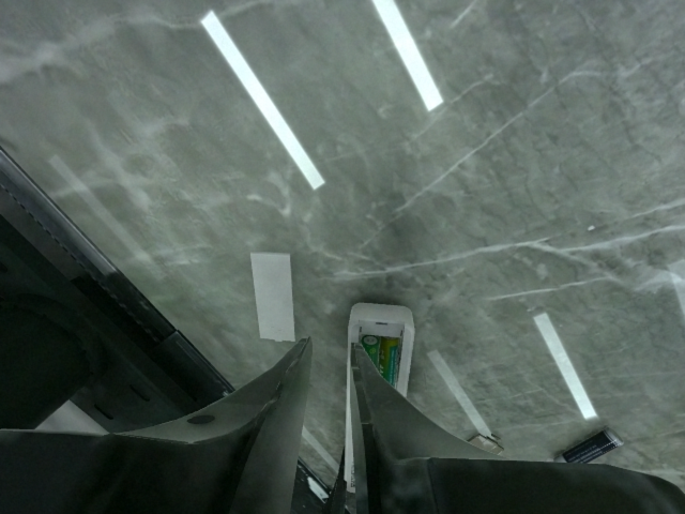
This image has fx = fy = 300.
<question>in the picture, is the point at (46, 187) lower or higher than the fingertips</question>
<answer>higher</answer>
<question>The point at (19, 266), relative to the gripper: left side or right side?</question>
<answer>left</answer>
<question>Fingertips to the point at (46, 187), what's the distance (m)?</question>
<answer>0.187 metres</answer>
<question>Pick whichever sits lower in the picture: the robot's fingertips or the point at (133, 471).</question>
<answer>the point at (133, 471)</answer>
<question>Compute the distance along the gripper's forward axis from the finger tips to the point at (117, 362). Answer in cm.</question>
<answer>1.5 centimetres</answer>
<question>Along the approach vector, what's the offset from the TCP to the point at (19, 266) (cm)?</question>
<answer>3.7 centimetres</answer>
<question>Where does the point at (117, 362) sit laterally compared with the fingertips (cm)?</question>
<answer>left 13.2 centimetres</answer>
